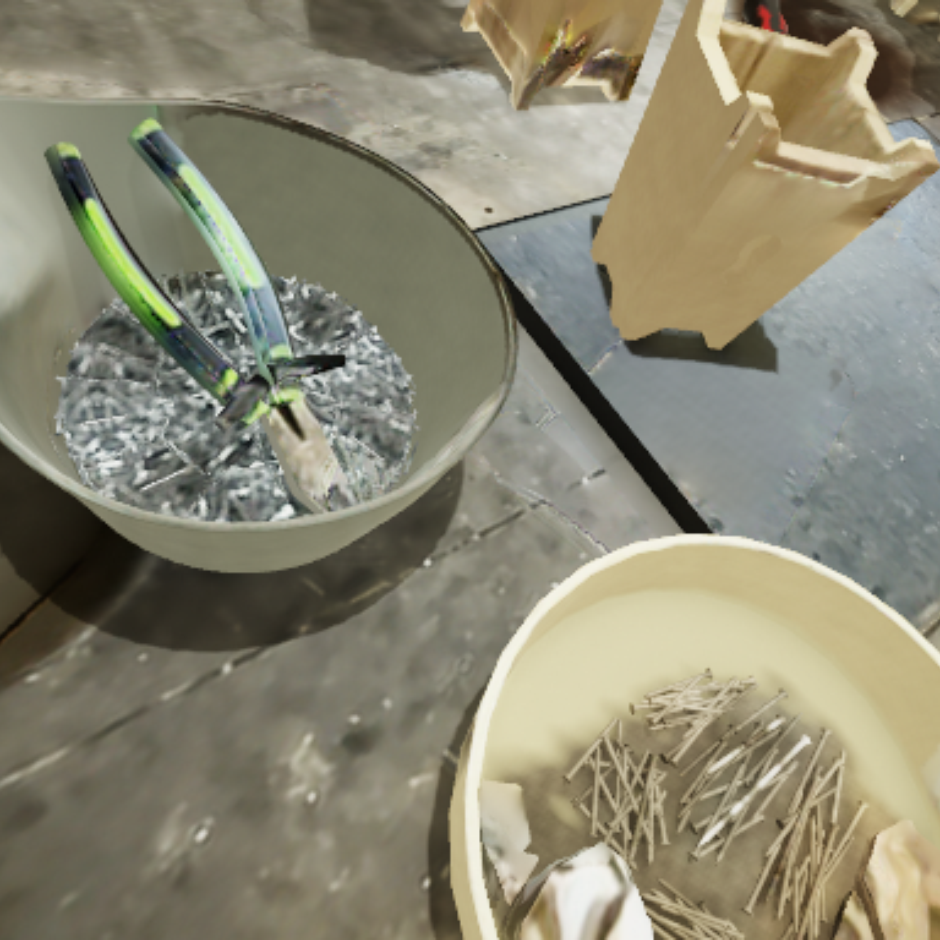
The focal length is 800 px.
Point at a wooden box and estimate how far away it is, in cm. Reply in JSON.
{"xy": [772, 187], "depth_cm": 39.5}
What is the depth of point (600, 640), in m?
0.39
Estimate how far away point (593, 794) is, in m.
0.35
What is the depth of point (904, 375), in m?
0.57
